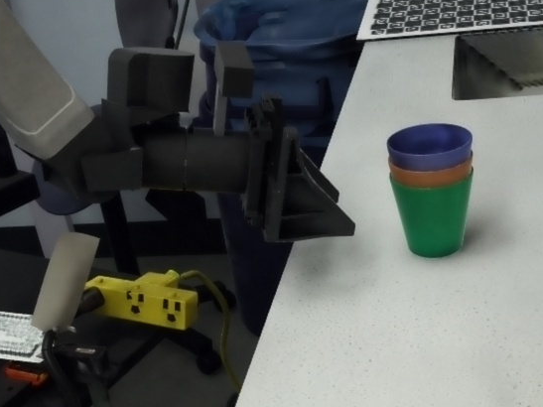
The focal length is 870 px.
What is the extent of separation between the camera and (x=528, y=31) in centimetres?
148.6

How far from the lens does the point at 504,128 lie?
1107 millimetres

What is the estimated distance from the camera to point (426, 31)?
1535 millimetres

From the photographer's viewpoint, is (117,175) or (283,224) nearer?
(117,175)

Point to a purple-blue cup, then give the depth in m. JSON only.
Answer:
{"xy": [435, 146], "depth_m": 0.849}

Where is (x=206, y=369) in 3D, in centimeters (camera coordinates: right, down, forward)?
(-16.3, 41.8, 217.9)

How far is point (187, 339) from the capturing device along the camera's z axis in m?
2.188

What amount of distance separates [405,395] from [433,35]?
98.4 cm

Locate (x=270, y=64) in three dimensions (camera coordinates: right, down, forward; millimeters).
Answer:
(-2, -284, 1816)

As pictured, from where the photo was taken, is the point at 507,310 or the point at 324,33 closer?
the point at 507,310

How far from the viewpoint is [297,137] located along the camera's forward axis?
2.407 ft

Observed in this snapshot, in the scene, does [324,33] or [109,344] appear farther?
[324,33]

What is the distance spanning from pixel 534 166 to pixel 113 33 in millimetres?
1764

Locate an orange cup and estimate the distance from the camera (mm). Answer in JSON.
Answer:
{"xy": [462, 169], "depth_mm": 792}

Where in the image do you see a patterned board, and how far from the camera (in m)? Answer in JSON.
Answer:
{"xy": [501, 0], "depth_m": 1.614}

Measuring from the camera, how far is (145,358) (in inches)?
90.78

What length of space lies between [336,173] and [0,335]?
17.74 inches

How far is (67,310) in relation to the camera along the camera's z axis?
2.509ft

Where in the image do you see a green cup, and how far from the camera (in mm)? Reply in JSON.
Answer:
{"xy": [434, 221], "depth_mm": 811}

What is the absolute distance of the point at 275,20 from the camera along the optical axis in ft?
7.454

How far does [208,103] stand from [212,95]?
0.049 metres
